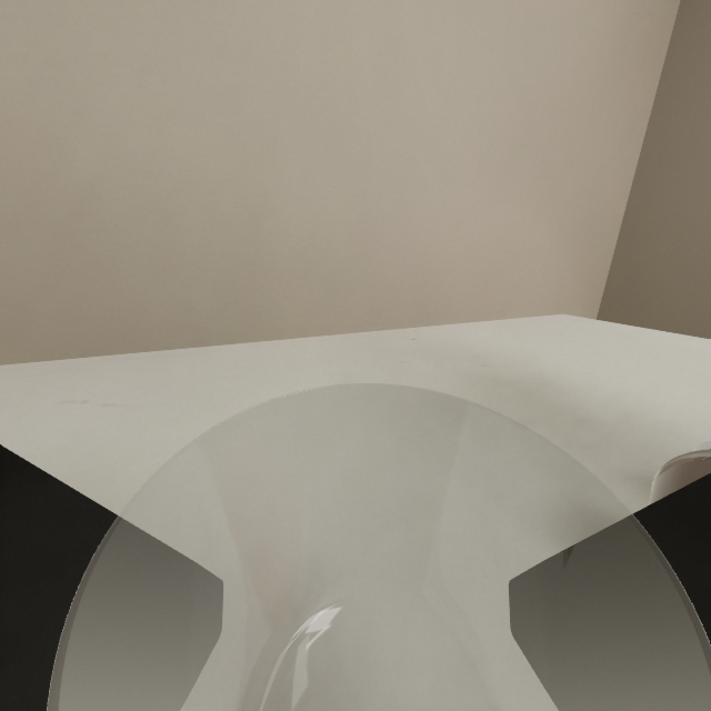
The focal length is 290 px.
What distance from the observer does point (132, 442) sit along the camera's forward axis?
0.793 ft

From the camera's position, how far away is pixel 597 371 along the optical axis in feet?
1.31

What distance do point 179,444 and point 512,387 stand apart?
349 millimetres

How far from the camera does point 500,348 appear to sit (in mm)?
500

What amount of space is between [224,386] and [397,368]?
0.724 feet

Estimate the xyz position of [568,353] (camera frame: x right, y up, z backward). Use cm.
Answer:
(34.1, 0.3, -47.2)

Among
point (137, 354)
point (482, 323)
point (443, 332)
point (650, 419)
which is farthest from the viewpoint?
point (482, 323)

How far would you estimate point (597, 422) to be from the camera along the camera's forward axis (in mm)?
274

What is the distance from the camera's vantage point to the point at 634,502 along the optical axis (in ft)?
0.60

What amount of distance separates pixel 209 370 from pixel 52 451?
180 mm

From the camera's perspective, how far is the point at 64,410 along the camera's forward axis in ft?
0.96

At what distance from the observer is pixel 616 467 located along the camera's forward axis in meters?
0.22

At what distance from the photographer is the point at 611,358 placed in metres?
0.45

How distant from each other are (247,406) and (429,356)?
0.28 m

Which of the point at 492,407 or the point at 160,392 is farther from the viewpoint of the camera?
the point at 160,392

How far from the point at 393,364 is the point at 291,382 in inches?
5.79

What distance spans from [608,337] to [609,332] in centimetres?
4.8

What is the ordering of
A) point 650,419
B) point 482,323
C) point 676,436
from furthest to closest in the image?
point 482,323 → point 650,419 → point 676,436

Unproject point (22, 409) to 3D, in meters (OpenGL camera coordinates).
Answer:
(-0.331, -0.054, -0.294)

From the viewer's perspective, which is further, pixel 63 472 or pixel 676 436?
pixel 676 436

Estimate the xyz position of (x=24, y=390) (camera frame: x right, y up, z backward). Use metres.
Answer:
(-0.376, -0.040, -0.335)

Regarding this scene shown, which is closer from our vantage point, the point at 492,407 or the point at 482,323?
the point at 492,407

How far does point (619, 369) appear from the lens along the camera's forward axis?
0.41 m
